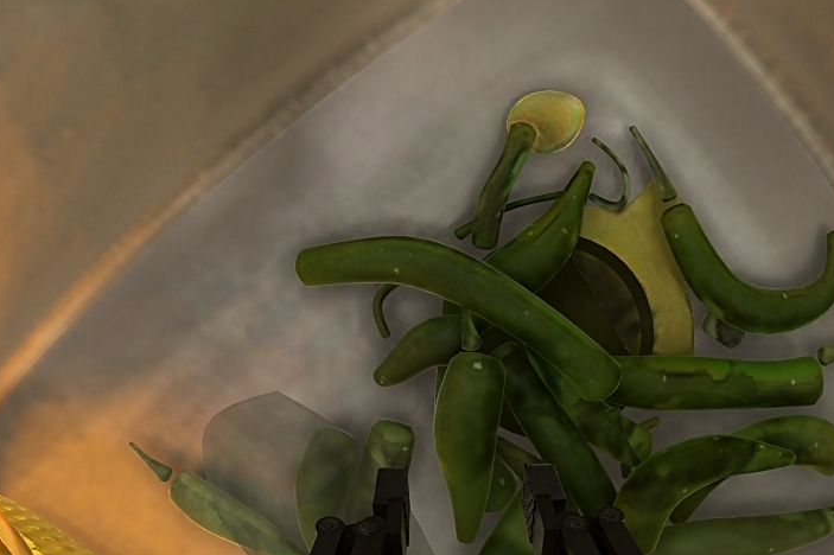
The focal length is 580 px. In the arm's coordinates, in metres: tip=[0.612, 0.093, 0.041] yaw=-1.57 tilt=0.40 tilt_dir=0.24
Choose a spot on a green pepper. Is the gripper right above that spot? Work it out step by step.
Green pepper: at (471, 446)
Where the gripper would land: (468, 464)
Error right in the image ≈ 0.001 m
Error up in the image ≈ 0.006 m
Image right, in the arm's axes = (cos(yaw), sin(yaw)) = (cos(-1.57), sin(-1.57)) = (0.001, -1.000)
Image up, in the arm's axes = (-sin(yaw), cos(yaw)) = (1.000, 0.001)
Move = error right × image right + error up × image up = 0.001 × (0.001, -1.000) + 0.006 × (1.000, 0.001) = (0.006, -0.001) m
New position = tip + move = (0.612, 0.093) + (0.006, -0.001) = (0.618, 0.092) m
Length of the move = √(0.006² + (-0.001)²) = 0.006 m
Lined up (within 0.02 m)? 0.006 < 0.02, so yes
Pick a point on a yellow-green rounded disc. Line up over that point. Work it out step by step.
Yellow-green rounded disc: at (560, 121)
Where the gripper would land: (468, 464)
Error right in the image ≈ 0.037 m
Error up in the image ≈ 0.125 m
Image right, in the arm's axes = (cos(yaw), sin(yaw)) = (cos(-1.57), sin(-1.57)) = (0.001, -1.000)
Image up, in the arm's axes = (-sin(yaw), cos(yaw)) = (1.000, 0.001)
Move = error right × image right + error up × image up = 0.037 × (0.001, -1.000) + 0.125 × (1.000, 0.001) = (0.125, -0.037) m
New position = tip + move = (0.612, 0.093) + (0.125, -0.037) = (0.737, 0.056) m
Length of the move = √(0.125² + (-0.037)²) = 0.130 m
Lined up before moving (within 0.02 m)? 0.130 ≥ 0.02, so no
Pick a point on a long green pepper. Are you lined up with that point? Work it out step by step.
Long green pepper: at (481, 285)
Where the gripper would land: (468, 464)
Error right in the image ≈ 0.005 m
Error up in the image ≈ 0.060 m
Image right, in the arm's axes = (cos(yaw), sin(yaw)) = (cos(-1.57), sin(-1.57)) = (0.001, -1.000)
Image up, in the arm's axes = (-sin(yaw), cos(yaw)) = (1.000, 0.001)
Move = error right × image right + error up × image up = 0.005 × (0.001, -1.000) + 0.060 × (1.000, 0.001) = (0.060, -0.005) m
New position = tip + move = (0.612, 0.093) + (0.060, -0.005) = (0.672, 0.088) m
Length of the move = √(0.060² + (-0.005)²) = 0.060 m
Lined up (within 0.02 m)? 0.060 ≥ 0.02, so no
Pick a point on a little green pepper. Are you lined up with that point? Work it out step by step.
Little green pepper: at (444, 332)
Where the gripper would land: (468, 464)
Error right in the image ≈ -0.009 m
Error up in the image ≈ 0.044 m
Image right, in the arm's axes = (cos(yaw), sin(yaw)) = (cos(-1.57), sin(-1.57)) = (0.001, -1.000)
Image up, in the arm's axes = (-sin(yaw), cos(yaw)) = (1.000, 0.001)
Move = error right × image right + error up × image up = -0.009 × (0.001, -1.000) + 0.044 × (1.000, 0.001) = (0.044, 0.009) m
New position = tip + move = (0.612, 0.093) + (0.044, 0.009) = (0.656, 0.102) m
Length of the move = √(0.044² + 0.009²) = 0.045 m
Lined up (within 0.02 m)? 0.045 ≥ 0.02, so no
